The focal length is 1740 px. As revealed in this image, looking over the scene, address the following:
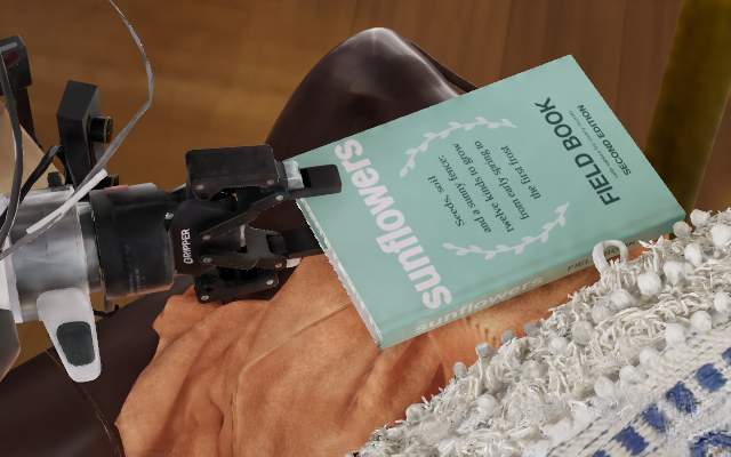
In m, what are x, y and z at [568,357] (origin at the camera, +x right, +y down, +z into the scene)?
(0.129, 0.082, 1.102)

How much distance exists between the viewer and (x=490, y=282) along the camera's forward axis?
1.19 metres

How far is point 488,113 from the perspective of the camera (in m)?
1.27

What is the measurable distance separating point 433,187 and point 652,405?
0.25m

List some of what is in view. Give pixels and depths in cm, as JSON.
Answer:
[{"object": "green book", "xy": [475, 184], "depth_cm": 123.3}]

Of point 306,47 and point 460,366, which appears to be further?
point 306,47

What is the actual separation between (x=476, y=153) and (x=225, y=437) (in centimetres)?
28.3

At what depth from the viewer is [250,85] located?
2480 millimetres

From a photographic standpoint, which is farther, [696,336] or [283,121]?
[283,121]

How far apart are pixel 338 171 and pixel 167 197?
4.63 inches

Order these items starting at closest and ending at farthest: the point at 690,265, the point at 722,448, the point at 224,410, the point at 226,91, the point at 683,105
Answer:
1. the point at 722,448
2. the point at 690,265
3. the point at 224,410
4. the point at 683,105
5. the point at 226,91

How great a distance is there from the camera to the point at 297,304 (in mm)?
1268

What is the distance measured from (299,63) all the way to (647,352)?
1.50 metres

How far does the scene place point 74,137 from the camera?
1.19 metres

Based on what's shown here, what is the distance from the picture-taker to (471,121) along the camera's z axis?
4.149ft

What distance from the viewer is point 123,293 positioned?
46.11 inches

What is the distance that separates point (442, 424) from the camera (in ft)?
3.67

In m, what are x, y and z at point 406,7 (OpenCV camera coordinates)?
(0.061, -0.330, 2.594)
